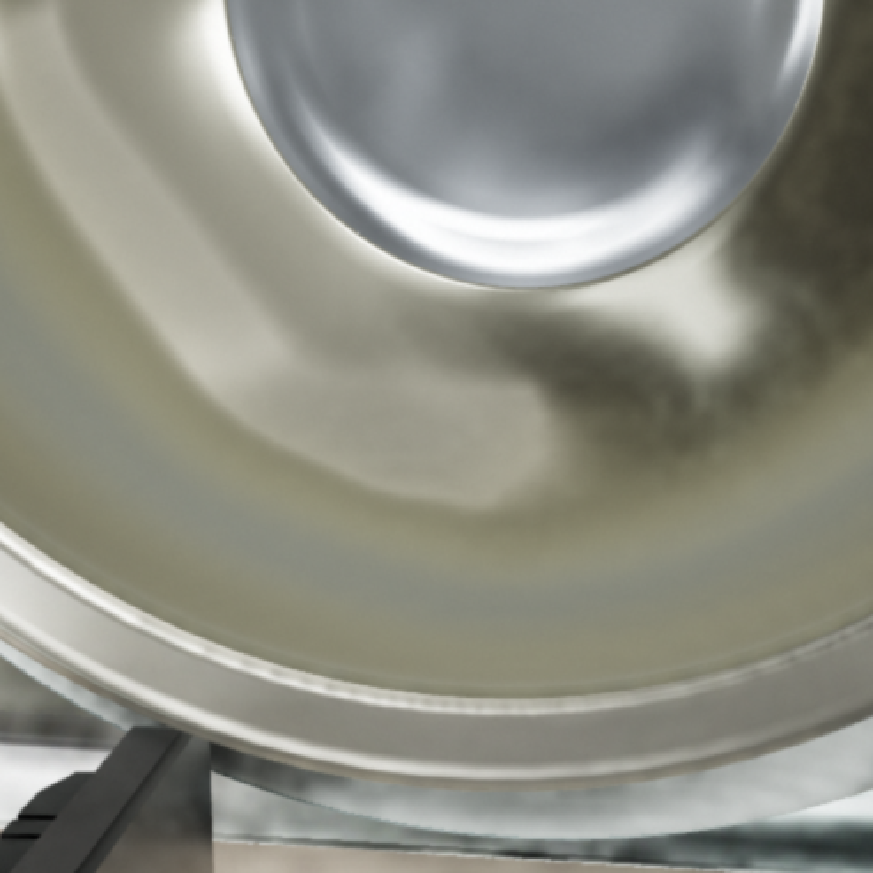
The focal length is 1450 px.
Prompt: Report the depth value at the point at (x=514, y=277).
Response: 0.158 meters

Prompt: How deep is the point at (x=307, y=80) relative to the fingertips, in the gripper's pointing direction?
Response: 0.017 meters

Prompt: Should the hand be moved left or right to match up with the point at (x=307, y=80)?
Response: Left

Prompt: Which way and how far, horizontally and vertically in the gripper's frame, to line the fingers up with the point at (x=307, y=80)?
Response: Left by 0.026 meters, up by 0.076 meters

